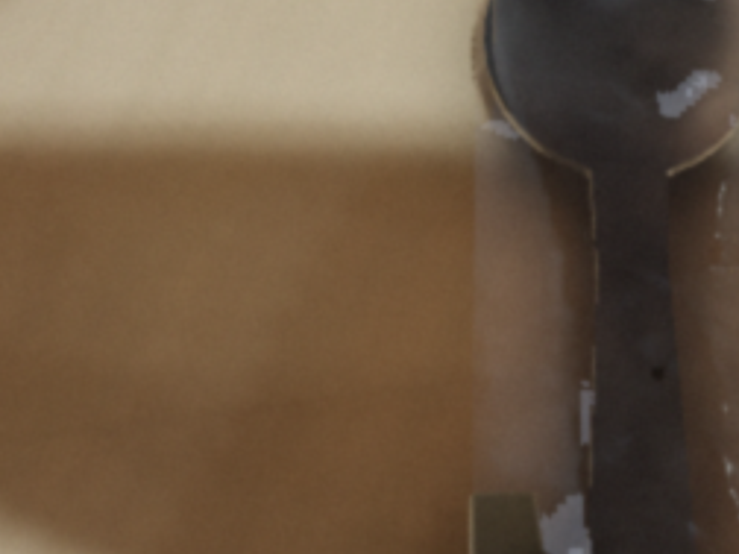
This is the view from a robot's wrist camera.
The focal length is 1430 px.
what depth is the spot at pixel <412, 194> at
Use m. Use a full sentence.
From where the picture was taken, the spot at pixel <412, 194> is about 0.205 m away.
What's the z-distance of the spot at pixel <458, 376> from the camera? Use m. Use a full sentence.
The spot at pixel <458, 376> appears at a camera distance of 0.193 m.
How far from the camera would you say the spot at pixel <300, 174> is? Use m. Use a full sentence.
From where the picture was taken, the spot at pixel <300, 174> is about 0.208 m away.
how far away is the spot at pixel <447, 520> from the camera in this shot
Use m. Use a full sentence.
In camera coordinates, the spot at pixel <447, 520> has a depth of 0.184 m.
